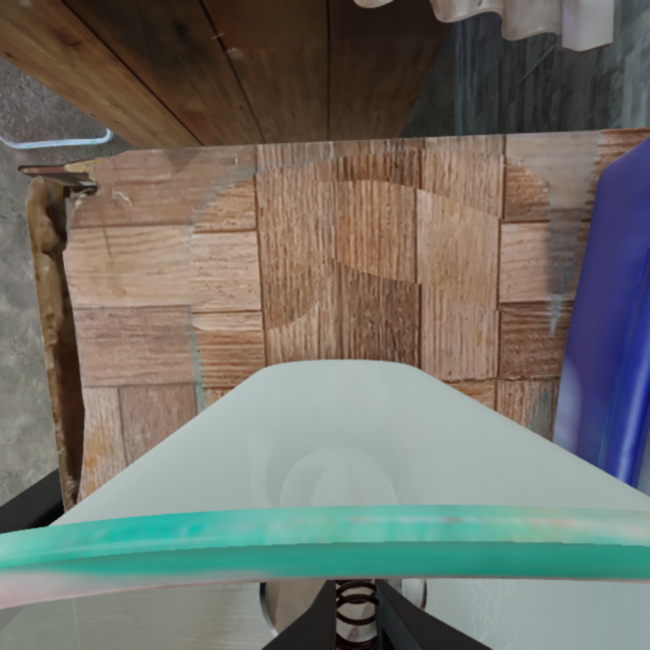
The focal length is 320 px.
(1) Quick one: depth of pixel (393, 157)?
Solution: 7.7 inches.
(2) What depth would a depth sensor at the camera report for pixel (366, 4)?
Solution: 10.1 inches.
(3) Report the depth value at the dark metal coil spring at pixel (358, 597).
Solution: 4.3 inches.
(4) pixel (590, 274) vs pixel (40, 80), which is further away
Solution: Pixel (40, 80).
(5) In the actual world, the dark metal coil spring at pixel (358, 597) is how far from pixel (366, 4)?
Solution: 14.8 inches.
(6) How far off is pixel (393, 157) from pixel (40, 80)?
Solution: 30.6 inches.
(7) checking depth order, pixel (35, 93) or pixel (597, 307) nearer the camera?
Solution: Pixel (597, 307).
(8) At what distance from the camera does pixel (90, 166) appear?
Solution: 7.7 inches.
